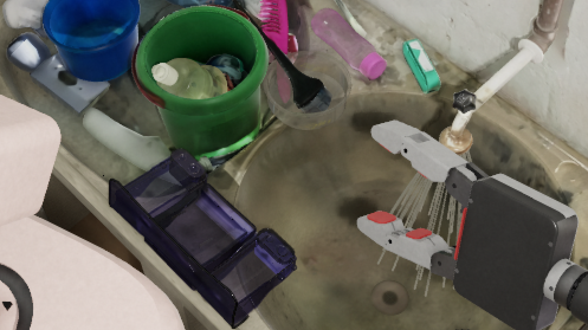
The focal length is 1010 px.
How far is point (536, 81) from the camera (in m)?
1.525
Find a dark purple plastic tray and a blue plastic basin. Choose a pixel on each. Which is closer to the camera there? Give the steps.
Dark purple plastic tray: pixel (218, 265), depth ≈ 144.0 cm
Blue plastic basin: pixel (89, 47), depth ≈ 176.6 cm
Comparison: 144.0 < 176.6
Closer: dark purple plastic tray
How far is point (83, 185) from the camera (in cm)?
155.5
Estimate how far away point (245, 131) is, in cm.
161.6
